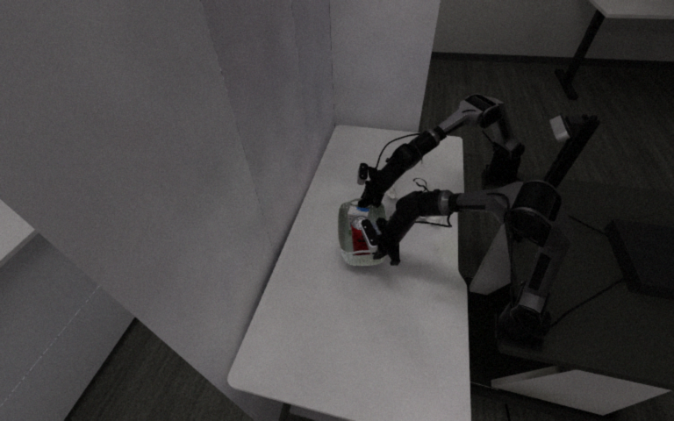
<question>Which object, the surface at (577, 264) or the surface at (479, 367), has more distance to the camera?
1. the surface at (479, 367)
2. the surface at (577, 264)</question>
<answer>1.</answer>
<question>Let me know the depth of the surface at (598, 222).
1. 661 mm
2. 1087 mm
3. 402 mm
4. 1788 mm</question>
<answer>2.</answer>
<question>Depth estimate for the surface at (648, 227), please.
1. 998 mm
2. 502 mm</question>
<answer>1.</answer>
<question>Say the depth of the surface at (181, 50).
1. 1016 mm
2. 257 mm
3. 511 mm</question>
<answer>3.</answer>
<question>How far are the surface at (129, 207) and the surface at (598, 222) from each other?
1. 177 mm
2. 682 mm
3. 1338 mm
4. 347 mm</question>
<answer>3.</answer>
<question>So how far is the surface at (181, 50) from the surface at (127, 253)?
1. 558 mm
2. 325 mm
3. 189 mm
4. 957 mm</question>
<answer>2.</answer>
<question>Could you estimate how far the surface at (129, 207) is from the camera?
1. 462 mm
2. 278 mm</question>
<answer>1.</answer>
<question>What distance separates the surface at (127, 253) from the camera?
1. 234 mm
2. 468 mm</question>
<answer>2.</answer>
